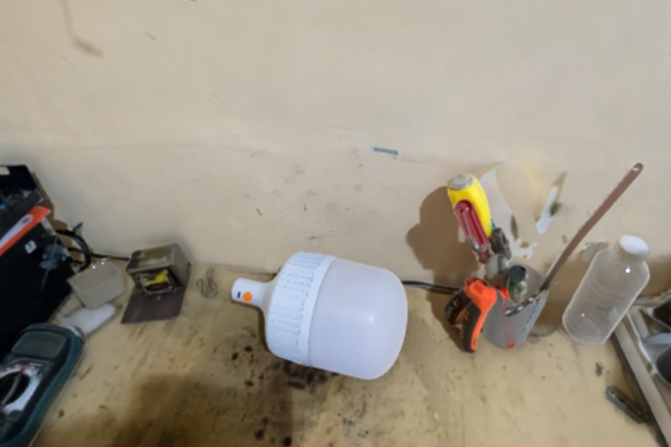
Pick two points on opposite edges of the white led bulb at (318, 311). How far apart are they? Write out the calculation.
Actual size ≈ 12.3 cm
Edge pixels: (306, 365), (331, 256)
Size in pixels = √((331 − 306)² + (365 − 256)²) = 112 px
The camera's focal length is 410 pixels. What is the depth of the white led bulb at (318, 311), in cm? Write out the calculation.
Distance from the camera = focal length × actual size / size in pixels = 410 × 12.3 / 112 = 45.0 cm
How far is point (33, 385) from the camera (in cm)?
44.8
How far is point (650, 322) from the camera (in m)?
0.493
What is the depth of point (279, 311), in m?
0.442
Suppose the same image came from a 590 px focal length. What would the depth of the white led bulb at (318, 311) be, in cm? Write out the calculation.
Distance from the camera = focal length × actual size / size in pixels = 590 × 12.3 / 112 = 64.8 cm
